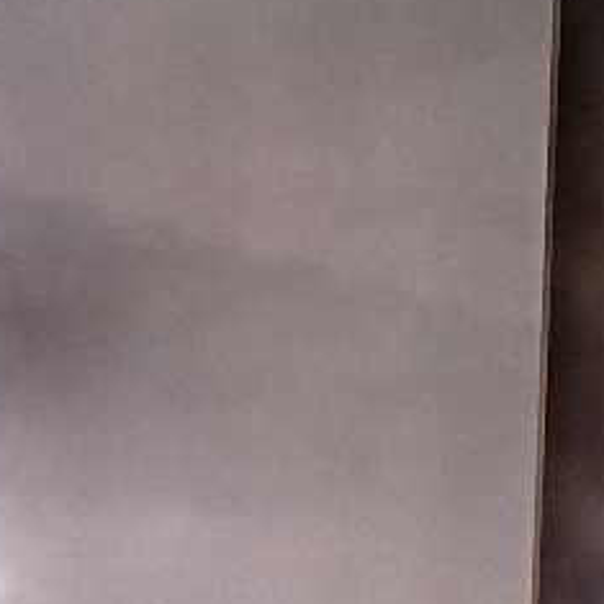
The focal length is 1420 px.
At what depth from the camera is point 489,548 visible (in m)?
0.149

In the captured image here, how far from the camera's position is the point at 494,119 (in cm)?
13.4

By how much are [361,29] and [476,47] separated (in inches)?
0.43

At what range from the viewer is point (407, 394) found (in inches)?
5.61

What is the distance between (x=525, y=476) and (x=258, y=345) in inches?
1.24

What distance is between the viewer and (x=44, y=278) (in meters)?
0.136

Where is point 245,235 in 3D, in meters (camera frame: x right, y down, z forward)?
(-0.005, -0.006, 0.136)

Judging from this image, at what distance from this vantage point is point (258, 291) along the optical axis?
13.8 centimetres

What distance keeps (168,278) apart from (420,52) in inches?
1.26

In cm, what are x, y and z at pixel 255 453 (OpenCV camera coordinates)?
(-0.5, 1.5, 14.3)

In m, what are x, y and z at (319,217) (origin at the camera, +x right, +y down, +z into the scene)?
(0.002, -0.008, 0.136)

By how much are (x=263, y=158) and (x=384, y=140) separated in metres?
0.011

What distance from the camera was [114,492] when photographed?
0.471 ft

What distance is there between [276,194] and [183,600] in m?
0.045

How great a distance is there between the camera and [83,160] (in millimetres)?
132

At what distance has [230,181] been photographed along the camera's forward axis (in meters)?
0.134

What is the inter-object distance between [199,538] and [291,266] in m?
0.031

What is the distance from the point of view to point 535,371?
0.143 metres
